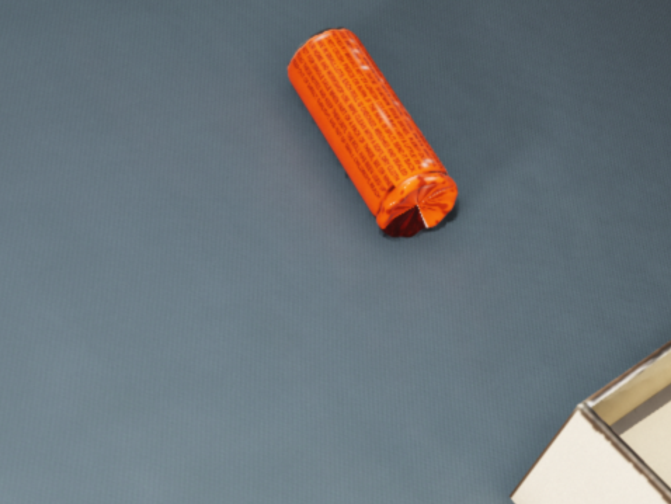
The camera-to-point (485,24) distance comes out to 443 millimeters.
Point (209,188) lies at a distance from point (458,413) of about 74 millimeters.
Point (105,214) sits 349 millimeters from the camera.
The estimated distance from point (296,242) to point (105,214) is 43 millimeters.
